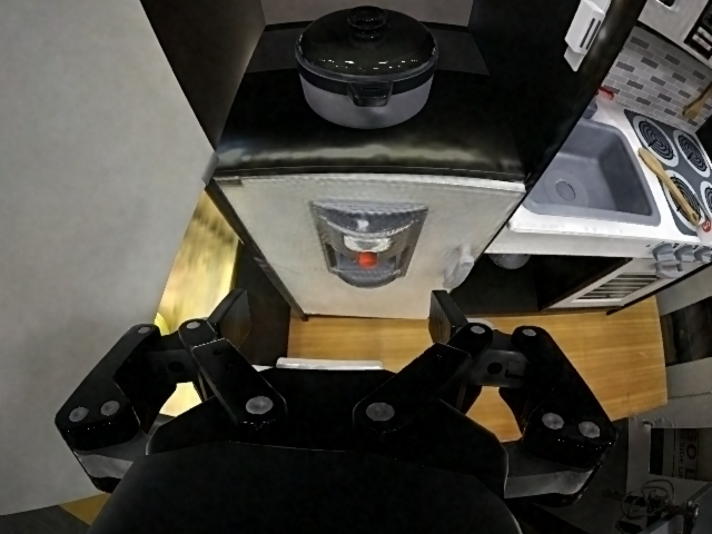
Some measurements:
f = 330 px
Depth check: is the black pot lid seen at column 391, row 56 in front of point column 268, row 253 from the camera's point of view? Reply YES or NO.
YES.
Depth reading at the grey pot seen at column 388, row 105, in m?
About 0.242 meters.
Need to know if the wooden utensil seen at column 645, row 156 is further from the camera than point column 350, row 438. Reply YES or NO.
YES.
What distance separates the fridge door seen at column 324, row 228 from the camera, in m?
About 0.344 meters.
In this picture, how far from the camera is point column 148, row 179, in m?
About 0.176 meters.
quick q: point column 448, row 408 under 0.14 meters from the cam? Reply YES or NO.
YES.
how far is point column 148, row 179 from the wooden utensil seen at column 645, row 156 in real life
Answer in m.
About 0.633 meters.
